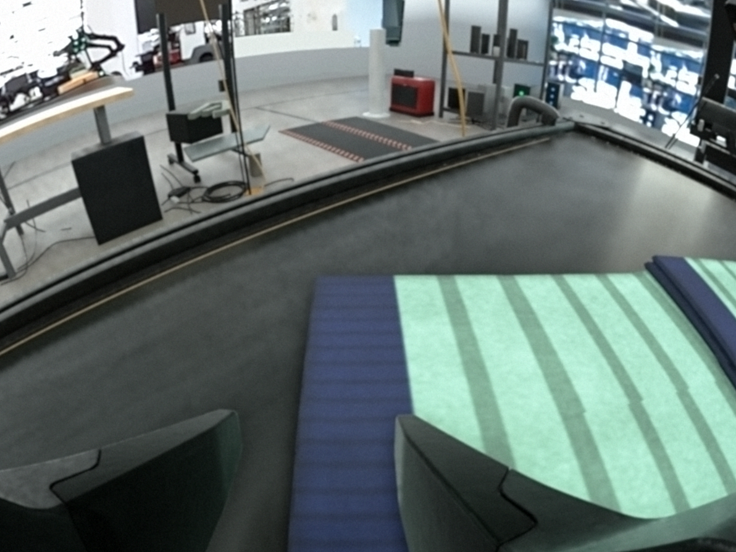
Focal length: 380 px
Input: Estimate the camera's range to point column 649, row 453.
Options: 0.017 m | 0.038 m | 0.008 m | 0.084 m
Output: 0.084 m
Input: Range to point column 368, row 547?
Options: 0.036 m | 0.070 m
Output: 0.070 m
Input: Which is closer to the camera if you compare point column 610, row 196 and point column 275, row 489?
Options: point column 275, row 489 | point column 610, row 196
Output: point column 275, row 489
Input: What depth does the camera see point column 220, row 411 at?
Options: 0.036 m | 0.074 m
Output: 0.074 m
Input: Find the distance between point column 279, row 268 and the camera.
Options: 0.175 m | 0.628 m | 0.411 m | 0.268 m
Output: 0.175 m
